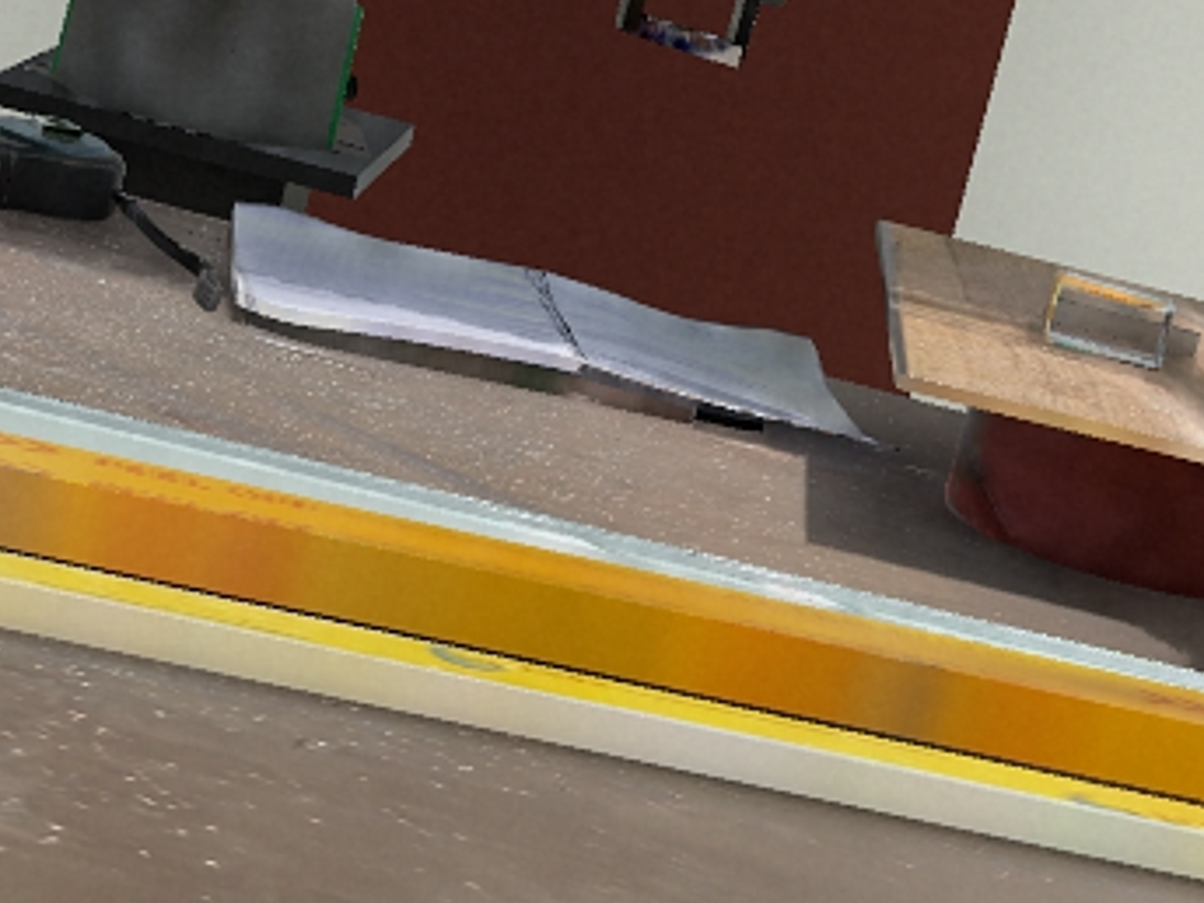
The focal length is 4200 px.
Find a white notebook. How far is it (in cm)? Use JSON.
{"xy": [383, 316], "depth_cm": 177.7}
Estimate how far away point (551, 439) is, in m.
1.709
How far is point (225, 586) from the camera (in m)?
1.340
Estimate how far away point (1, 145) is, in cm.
187.3
